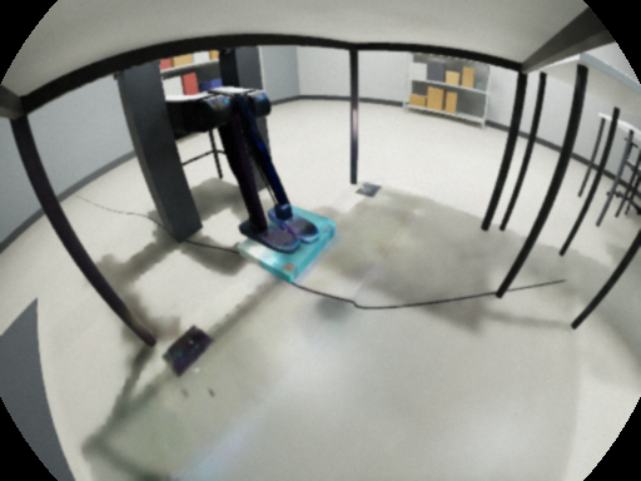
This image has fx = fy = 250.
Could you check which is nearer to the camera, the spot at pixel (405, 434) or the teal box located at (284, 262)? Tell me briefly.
Closer: the spot at pixel (405, 434)
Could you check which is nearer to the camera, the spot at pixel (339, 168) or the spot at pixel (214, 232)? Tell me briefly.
Closer: the spot at pixel (214, 232)
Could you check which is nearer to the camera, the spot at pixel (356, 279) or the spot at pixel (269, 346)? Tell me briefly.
Closer: the spot at pixel (269, 346)
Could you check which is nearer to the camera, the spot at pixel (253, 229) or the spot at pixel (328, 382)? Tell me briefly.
Closer: the spot at pixel (328, 382)
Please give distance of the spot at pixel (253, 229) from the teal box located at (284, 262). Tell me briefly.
Best guess: 18.8 centimeters.
